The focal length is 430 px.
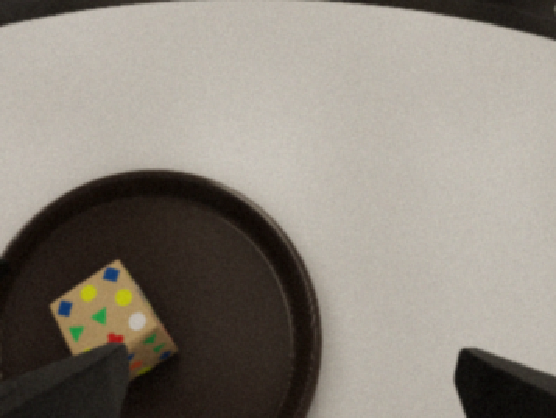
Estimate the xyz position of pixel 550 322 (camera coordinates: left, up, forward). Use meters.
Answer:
(-0.233, -0.090, 0.307)

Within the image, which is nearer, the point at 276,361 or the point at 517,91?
the point at 276,361

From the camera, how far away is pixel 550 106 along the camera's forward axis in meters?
0.439

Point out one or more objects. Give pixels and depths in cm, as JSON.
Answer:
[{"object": "tan puzzle cube", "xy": [81, 311], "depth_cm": 24.2}]

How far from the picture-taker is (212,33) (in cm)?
46.7

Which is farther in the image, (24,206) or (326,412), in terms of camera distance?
(24,206)

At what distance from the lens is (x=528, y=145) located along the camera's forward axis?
40.3cm

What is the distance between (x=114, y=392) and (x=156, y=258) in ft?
0.791

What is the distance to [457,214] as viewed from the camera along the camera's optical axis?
0.355 metres

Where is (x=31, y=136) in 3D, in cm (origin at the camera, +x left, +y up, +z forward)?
(25.0, 8.0, 38.9)

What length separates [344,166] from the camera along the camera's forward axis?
0.375 m

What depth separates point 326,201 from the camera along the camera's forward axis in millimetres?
356

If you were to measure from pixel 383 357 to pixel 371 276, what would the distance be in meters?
0.064

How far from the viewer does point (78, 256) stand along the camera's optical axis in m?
0.321

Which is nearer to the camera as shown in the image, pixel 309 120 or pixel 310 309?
pixel 310 309

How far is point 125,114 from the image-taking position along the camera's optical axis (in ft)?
1.317

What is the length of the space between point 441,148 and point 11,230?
405mm

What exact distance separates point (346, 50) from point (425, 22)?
137 mm
